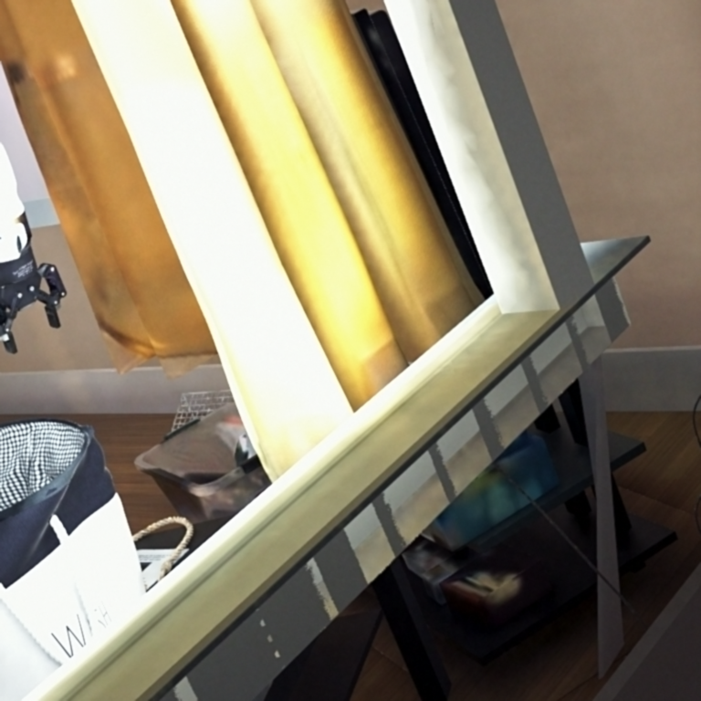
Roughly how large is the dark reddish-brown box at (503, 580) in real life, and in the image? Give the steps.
True size ≈ 19.9 cm
Opposite edges: (454, 614), (538, 558)
Size in pixels = √((538 − 454)² + (614 − 558)²) = 101 px
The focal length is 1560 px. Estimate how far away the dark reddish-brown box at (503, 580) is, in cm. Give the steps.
Depth = focal length × true size ÷ size in pixels = 1560 × 19.9 ÷ 101 = 307.4 cm
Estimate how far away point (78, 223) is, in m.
4.301
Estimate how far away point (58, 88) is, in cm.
399.4
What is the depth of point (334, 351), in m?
2.380
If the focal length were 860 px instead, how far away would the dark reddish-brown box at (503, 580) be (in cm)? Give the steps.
Depth = focal length × true size ÷ size in pixels = 860 × 19.9 ÷ 101 = 169.4 cm
